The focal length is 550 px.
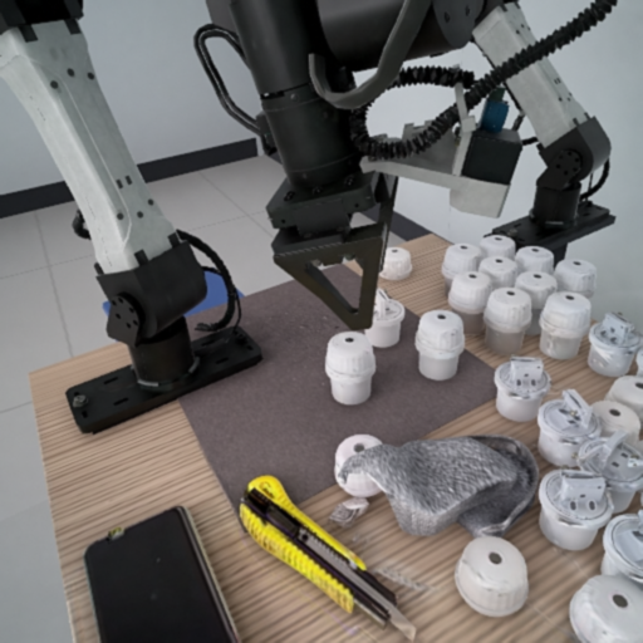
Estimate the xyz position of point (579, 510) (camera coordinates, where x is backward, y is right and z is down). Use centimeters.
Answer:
(-38.9, 18.3, 13.4)

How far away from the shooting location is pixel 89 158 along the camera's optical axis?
17.40 inches

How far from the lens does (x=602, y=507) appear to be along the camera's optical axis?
1.278ft

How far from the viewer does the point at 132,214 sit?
468mm

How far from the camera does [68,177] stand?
464 mm

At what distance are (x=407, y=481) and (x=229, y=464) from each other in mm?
168

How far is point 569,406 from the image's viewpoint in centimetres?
45.4

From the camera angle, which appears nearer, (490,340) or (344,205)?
(344,205)

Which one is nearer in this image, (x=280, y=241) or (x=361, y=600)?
(x=280, y=241)

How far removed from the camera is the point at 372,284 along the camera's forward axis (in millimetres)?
339

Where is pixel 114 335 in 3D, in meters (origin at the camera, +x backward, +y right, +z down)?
(-0.522, -0.197, 0.014)

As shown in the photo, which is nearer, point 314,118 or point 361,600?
point 314,118

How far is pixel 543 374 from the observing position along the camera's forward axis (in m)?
0.510

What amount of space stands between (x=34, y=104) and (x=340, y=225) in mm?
293

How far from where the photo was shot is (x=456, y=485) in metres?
0.414

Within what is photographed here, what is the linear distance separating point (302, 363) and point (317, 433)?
10.9cm

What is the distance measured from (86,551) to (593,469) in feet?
1.276
